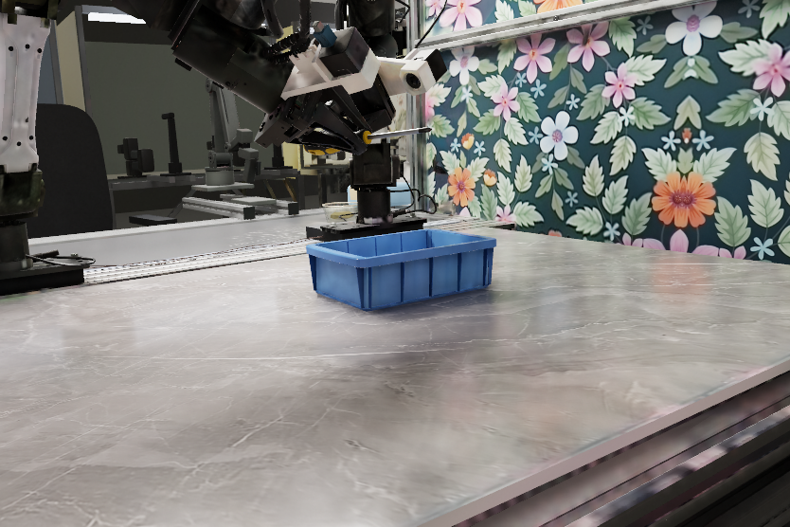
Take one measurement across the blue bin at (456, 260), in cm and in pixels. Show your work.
Real span ~ 22.0 cm
Edges: (312, 281), (493, 257)
Apparent span = sqrt((493 - 312)**2 + (281 - 257)**2) = 183 px
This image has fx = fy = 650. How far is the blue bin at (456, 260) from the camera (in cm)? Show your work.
Distance = focal length * real span / apparent span = 650 * 22.0 / 183 = 78.1 cm
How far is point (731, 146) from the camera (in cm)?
97.5
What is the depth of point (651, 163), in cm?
108.7
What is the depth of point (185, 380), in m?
0.52
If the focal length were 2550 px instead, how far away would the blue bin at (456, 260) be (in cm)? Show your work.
Distance = focal length * real span / apparent span = 2550 * 22.0 / 183 = 306.6 cm
